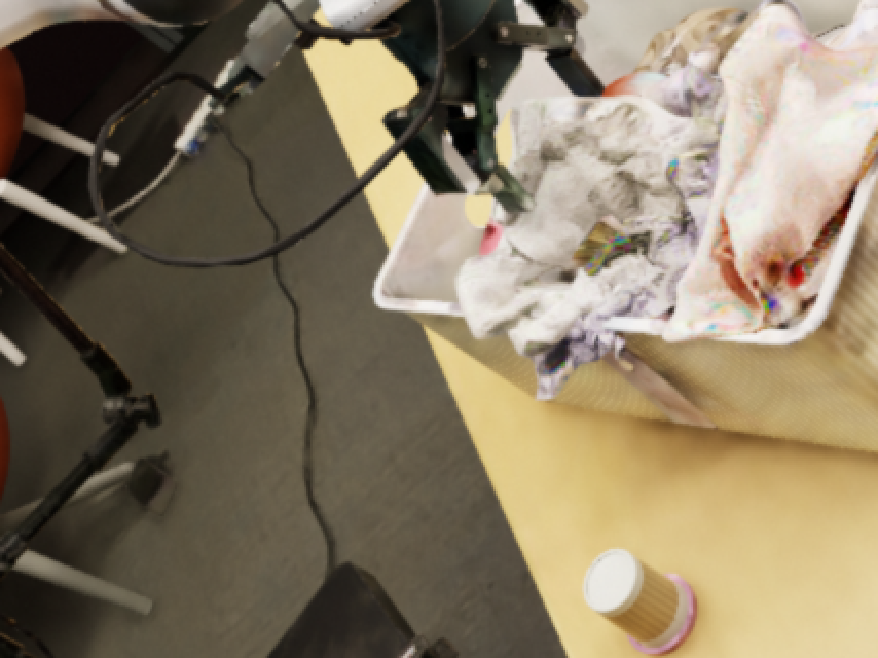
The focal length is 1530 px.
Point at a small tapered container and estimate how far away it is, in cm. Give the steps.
Position in the image: (624, 603)
Edges: (590, 567), (682, 628)
Span in pixels = √((682 − 590)² + (628 − 567)²) = 110 px
Actual span ≈ 6.4 cm
Distance from the camera = focal length × actual span / span in pixels = 1530 × 6.4 / 110 = 89.0 cm
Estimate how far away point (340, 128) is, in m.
1.604
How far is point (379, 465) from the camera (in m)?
2.484
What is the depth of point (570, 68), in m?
0.934
